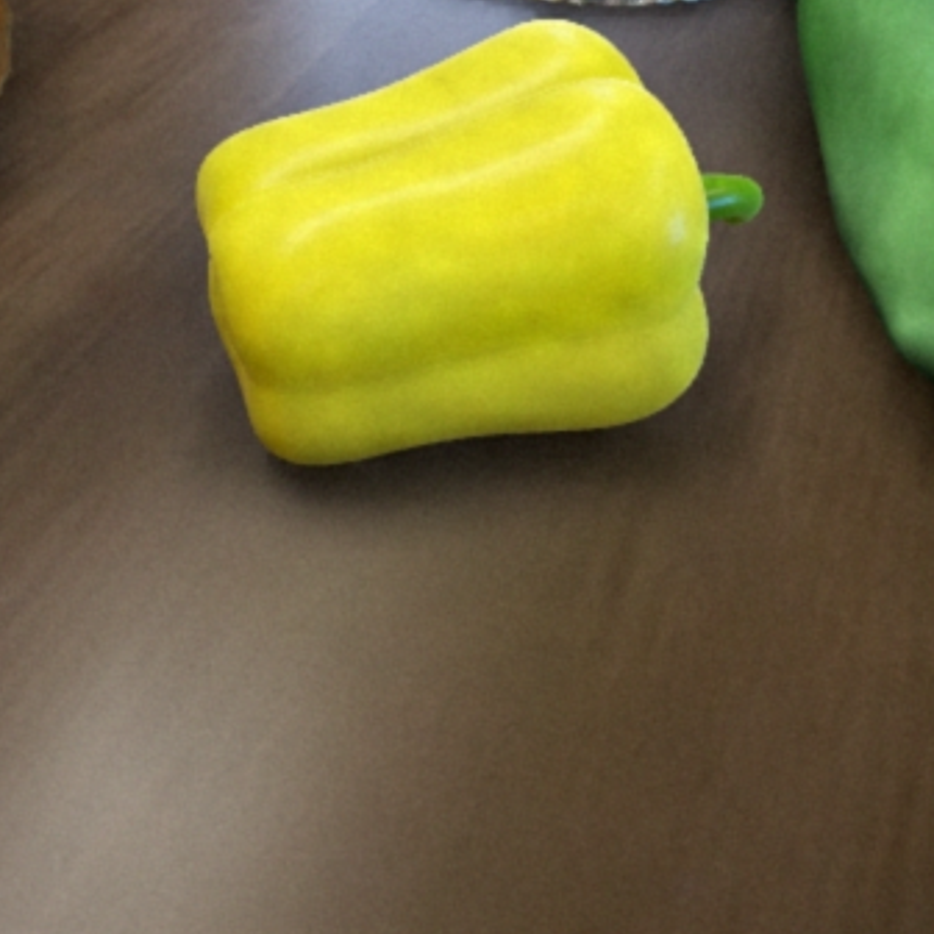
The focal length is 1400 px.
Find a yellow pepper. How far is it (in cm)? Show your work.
Position in the image: (423, 315)
Endpoints: (225, 347), (712, 175)
Apparent size = sqrt((712 - 225)^2 + (347 - 175)^2) = 516 px
Physical size: about 5.7 cm
Distance = focal length * physical size / apparent size = 1400 * 5.7 / 516 = 15.5 cm
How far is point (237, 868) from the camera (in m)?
0.131
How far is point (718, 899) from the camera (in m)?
0.133
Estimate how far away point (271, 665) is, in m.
0.149
